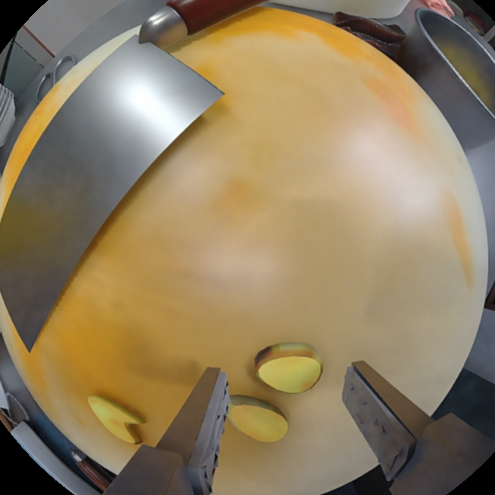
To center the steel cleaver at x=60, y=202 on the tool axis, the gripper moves 0.107 m to the left and 0.067 m up.
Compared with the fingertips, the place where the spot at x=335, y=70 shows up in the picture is higher.
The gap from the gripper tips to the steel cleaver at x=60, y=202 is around 0.127 m.
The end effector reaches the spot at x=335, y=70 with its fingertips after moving 0.030 m to the right, 0.138 m up and 0.020 m forward.
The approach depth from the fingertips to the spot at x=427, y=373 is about 0.019 m.
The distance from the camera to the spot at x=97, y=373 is 0.078 m.
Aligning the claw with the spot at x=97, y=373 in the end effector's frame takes 0.096 m to the left and 0.022 m down.
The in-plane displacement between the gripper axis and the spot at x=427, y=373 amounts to 0.080 m to the right and 0.022 m down.
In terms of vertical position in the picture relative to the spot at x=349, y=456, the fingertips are further up.
